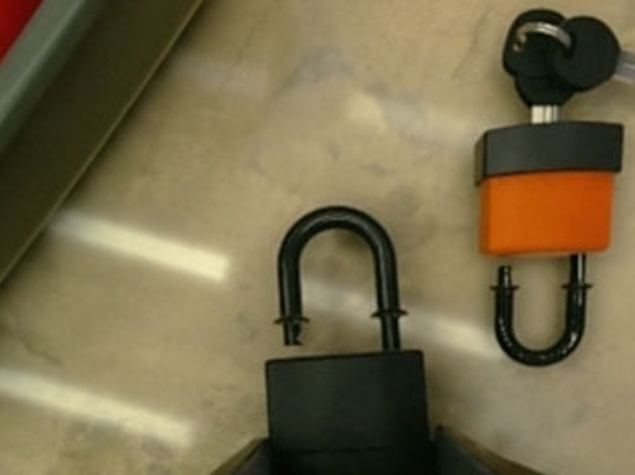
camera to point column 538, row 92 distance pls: 0.17 m.
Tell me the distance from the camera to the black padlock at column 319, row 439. 0.12 m.
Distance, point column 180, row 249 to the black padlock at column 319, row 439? 0.10 m.
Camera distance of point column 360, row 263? 0.17 m.
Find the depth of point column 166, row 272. 0.18 m.
